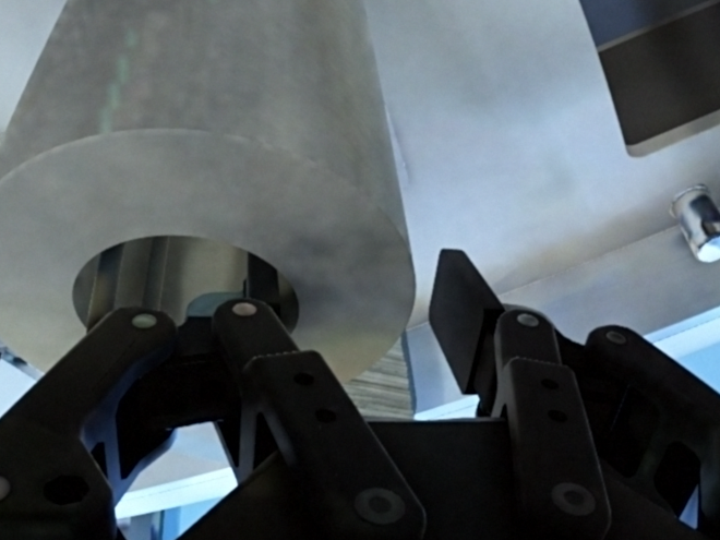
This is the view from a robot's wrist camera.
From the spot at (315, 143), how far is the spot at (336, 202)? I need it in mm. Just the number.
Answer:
12
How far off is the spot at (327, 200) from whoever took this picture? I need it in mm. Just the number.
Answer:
126
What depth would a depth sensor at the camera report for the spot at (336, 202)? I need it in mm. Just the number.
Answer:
127
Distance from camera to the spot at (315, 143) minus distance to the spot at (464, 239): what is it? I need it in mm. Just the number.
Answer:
-504
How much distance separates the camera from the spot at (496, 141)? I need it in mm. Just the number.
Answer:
539
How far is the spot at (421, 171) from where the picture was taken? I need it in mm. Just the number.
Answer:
558
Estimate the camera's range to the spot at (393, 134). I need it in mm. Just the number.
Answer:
522
